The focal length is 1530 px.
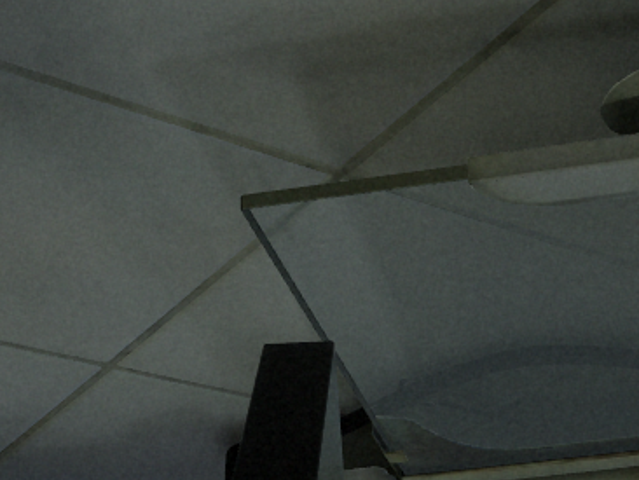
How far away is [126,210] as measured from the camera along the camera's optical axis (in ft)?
1.111

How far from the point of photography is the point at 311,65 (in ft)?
0.963

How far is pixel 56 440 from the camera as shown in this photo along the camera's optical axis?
0.453m

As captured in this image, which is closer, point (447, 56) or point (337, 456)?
point (337, 456)

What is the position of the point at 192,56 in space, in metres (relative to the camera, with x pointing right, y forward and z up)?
(-0.024, 0.290, 0.034)

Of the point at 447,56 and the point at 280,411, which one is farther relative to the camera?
the point at 447,56

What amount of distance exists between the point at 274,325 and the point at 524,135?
0.101 m

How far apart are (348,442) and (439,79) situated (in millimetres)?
189

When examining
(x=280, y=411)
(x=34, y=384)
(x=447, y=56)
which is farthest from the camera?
(x=34, y=384)

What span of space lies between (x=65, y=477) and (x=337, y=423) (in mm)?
339

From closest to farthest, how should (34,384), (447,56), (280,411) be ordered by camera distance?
1. (280,411)
2. (447,56)
3. (34,384)

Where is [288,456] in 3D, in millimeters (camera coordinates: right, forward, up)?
(-3, 132, -19)

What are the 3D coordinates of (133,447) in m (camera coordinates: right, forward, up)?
(-0.056, 0.459, -0.062)

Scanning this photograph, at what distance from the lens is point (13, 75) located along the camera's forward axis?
0.295 m

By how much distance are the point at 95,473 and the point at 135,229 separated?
153 mm

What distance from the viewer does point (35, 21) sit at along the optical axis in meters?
0.280

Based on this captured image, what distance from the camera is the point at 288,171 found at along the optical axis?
0.327 metres

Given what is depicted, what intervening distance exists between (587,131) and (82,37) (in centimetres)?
10.5

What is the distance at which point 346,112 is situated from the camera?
1.010ft

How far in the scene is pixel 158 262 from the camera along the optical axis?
36.0 cm

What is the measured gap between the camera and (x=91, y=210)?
1.110 feet

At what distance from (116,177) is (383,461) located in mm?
183
